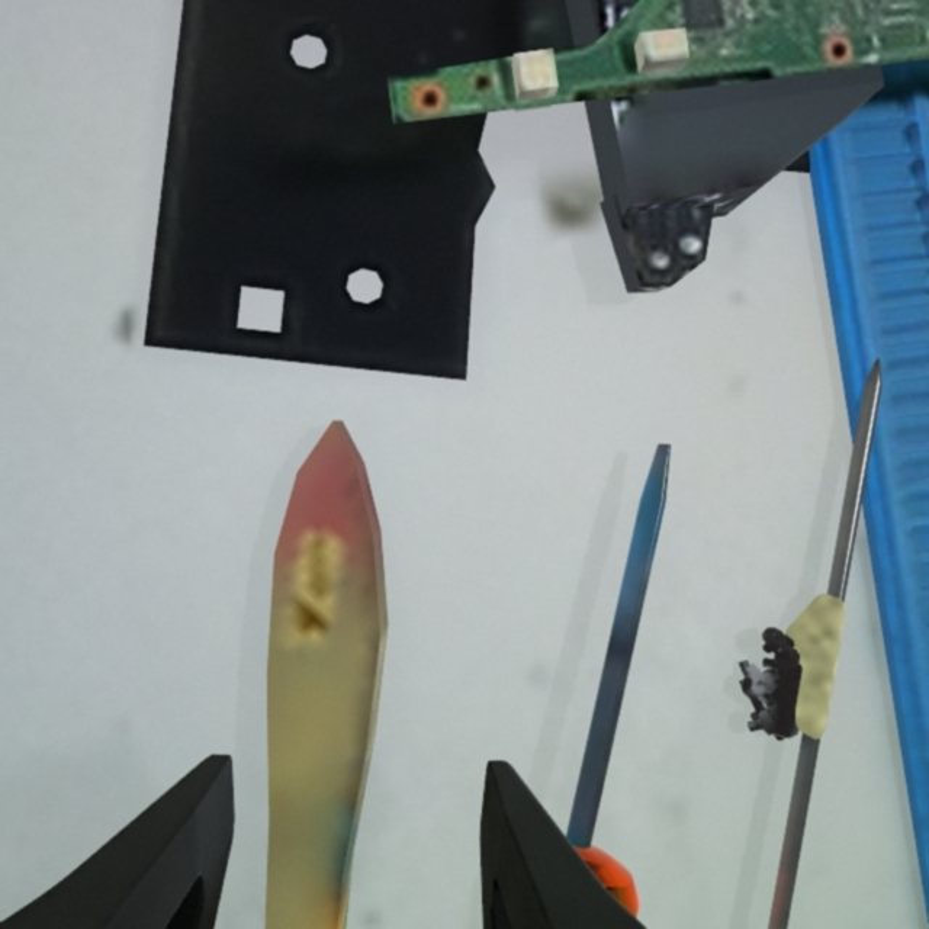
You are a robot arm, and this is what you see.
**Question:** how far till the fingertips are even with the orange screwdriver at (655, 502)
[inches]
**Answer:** 1.2 in

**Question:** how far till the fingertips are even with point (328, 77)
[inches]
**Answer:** 2.5 in

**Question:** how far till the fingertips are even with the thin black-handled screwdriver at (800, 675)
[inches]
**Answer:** 0.9 in

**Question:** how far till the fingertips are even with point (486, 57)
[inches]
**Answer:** 2.6 in

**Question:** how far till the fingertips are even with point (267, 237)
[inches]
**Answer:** 2.0 in

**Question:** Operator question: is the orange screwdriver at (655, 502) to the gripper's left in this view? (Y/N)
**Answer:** N

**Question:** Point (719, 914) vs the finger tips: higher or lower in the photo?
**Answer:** lower

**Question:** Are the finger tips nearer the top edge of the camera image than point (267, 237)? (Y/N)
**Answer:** N

